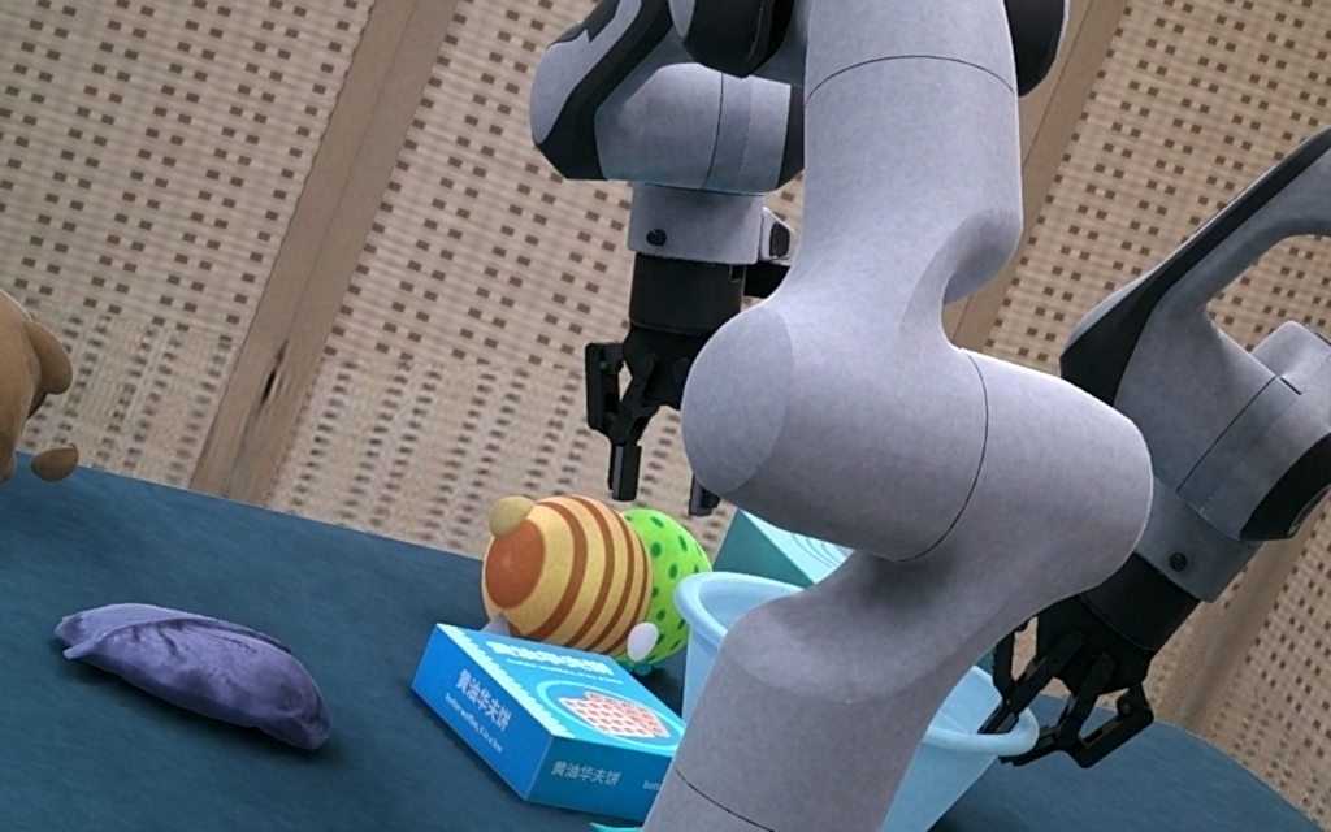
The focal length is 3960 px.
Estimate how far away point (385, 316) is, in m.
3.355
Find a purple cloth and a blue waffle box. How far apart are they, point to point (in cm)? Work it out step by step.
Purple cloth: pixel (250, 694), depth ≈ 223.9 cm
Blue waffle box: pixel (575, 716), depth ≈ 238.3 cm
Offset in the image plane ≈ 18.2 cm
Depth offset = 238.3 - 223.9 = 14.4 cm
Distance = sqrt(offset in the image plane^2 + depth offset^2) = sqrt(18.2^2 + 14.4^2) = 23.2 cm
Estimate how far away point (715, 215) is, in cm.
260.6
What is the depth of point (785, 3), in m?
2.101
